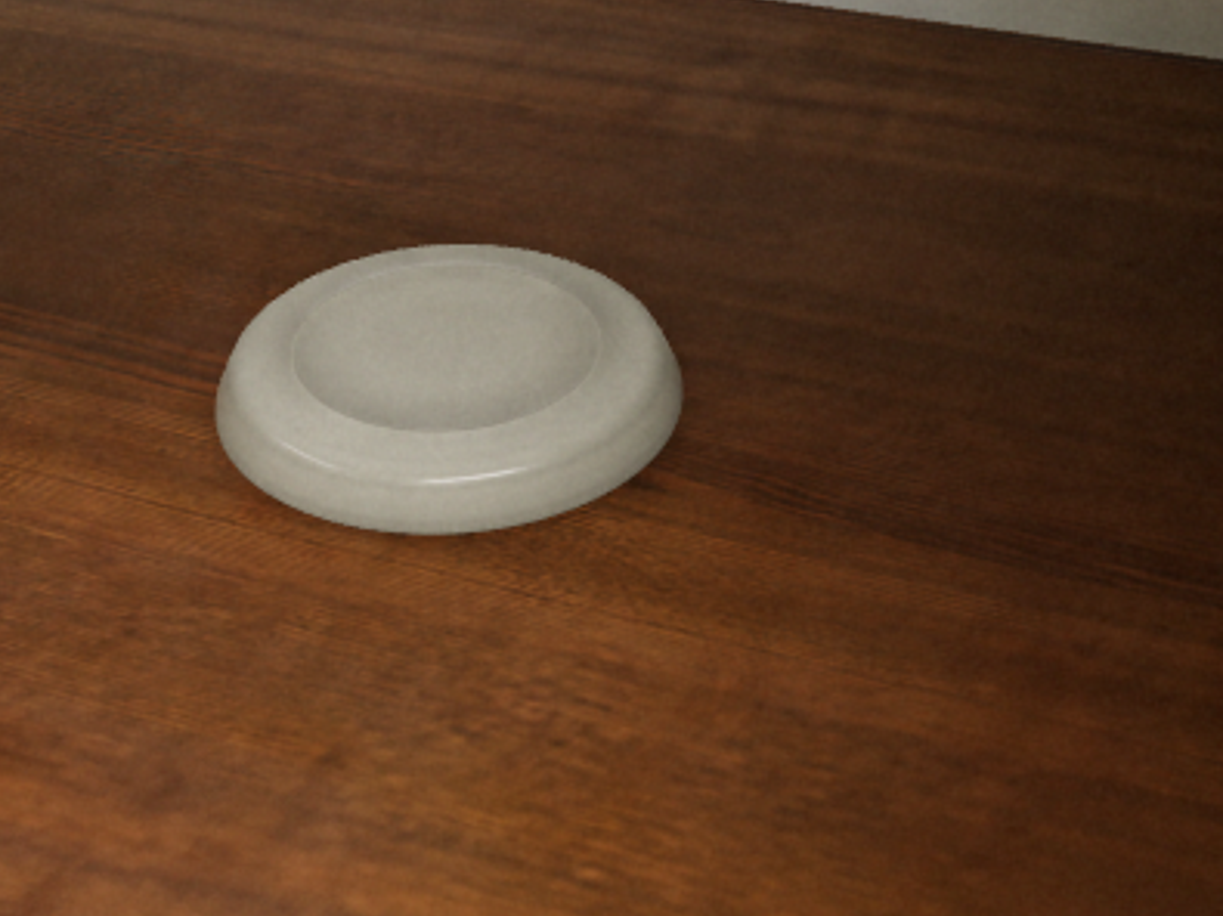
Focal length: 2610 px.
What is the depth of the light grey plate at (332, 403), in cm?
100.8
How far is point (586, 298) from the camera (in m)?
1.042
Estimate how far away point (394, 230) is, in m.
1.141
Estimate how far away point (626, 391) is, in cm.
98.5
